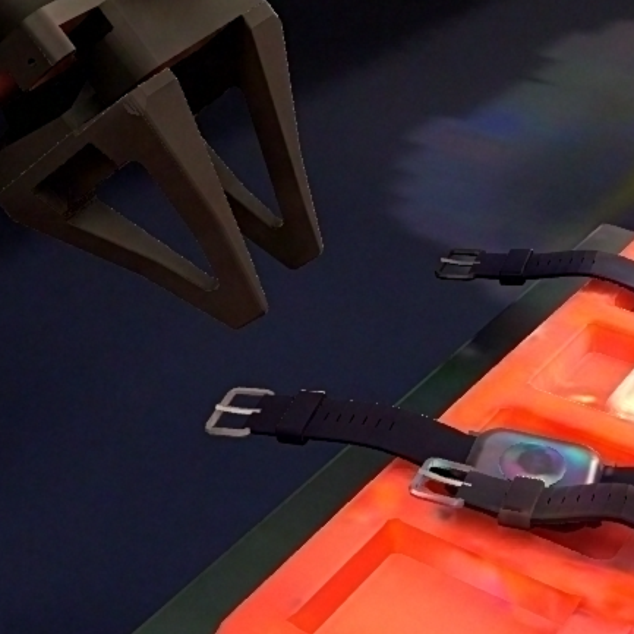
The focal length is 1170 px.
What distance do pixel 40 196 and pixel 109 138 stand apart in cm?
3.5

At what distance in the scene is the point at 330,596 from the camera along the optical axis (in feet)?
1.133

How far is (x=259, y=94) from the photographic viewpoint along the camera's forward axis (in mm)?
358

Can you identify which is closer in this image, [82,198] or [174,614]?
[82,198]

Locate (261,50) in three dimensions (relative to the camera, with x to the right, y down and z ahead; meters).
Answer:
(-0.017, -0.081, 0.353)

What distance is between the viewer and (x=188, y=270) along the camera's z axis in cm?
34.8

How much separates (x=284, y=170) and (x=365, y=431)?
9.1 centimetres

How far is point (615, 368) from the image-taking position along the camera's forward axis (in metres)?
0.454

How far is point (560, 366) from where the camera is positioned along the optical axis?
1.458 ft

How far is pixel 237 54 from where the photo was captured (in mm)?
355

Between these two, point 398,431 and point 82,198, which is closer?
point 82,198

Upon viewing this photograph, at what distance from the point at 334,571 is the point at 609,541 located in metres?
0.091

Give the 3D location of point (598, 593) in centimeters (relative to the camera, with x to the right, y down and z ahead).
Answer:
(8.0, 7.9, 33.1)

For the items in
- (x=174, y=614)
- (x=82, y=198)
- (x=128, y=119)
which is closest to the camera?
(x=128, y=119)

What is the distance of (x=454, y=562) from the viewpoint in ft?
1.166

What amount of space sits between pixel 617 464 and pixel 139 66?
205 mm

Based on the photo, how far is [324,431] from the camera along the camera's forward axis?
39.5cm
